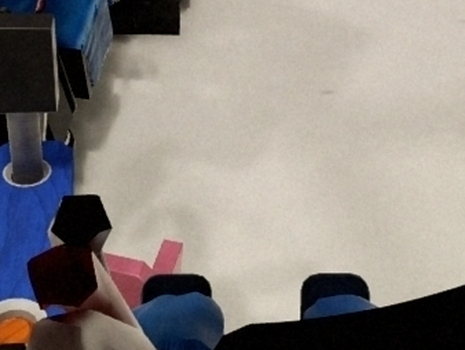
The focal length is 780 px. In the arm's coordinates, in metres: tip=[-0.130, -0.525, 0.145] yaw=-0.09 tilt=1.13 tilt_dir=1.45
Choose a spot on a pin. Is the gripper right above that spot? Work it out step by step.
Pin: at (11, 40)
Going straight down, the gripper lands: below the picture
Error right in the picture ~ -0.051 m
Error up in the picture ~ 0.078 m
Picture right, in the arm's axes = (cos(yaw), sin(yaw)) = (cos(-0.09), sin(-0.09)) = (0.996, -0.090)
Picture up, in the arm's axes = (-sin(yaw), cos(yaw)) = (0.090, 0.996)
Move = error right * picture right + error up * picture up = -0.051 * (0.996, -0.090) + 0.078 * (0.090, 0.996) = (-0.044, 0.082) m
Target = tip + move = (-0.130, -0.525) + (-0.044, 0.082) = (-0.174, -0.443) m
Distance to move = sqrt((-0.044)**2 + 0.082**2) = 0.093 m
Lined up (within 0.02 m)? 0.093 >= 0.02, so no
